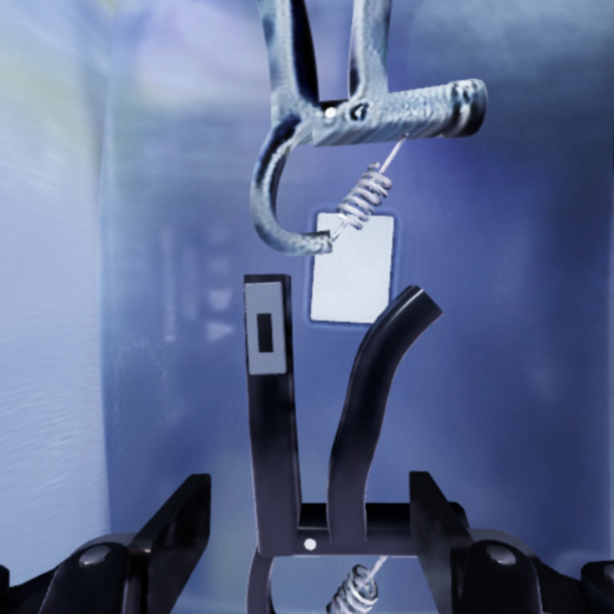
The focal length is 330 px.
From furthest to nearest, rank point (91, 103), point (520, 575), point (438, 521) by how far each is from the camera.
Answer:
point (91, 103), point (438, 521), point (520, 575)

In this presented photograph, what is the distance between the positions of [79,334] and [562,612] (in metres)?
0.163

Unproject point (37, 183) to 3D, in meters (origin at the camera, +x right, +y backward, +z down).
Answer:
(-0.092, -0.119, -0.043)

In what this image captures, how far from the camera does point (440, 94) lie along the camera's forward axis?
0.358ft

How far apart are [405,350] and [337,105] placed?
9.1 centimetres

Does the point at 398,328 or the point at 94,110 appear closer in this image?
the point at 398,328

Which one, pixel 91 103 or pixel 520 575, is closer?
pixel 520 575

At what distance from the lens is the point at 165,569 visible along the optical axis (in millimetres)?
81

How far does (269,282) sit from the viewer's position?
11.8 cm

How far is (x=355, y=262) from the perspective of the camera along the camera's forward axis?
13.6cm

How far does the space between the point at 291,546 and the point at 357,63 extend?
17.5cm

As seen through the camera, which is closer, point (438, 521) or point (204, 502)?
point (438, 521)

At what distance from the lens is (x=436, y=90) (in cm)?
10.9

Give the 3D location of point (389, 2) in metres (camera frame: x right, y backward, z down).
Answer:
(0.030, -0.109, -0.107)

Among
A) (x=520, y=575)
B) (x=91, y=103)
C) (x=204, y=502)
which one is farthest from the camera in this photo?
(x=91, y=103)

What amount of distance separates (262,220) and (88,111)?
8.6 centimetres

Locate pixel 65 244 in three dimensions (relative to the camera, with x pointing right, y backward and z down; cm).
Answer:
(-9.0, -13.1, -2.4)

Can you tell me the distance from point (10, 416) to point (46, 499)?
34 mm

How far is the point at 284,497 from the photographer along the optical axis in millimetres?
121

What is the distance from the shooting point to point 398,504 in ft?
0.430

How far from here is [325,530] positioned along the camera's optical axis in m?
0.123

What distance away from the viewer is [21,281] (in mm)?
117

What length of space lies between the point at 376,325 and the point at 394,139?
0.073m
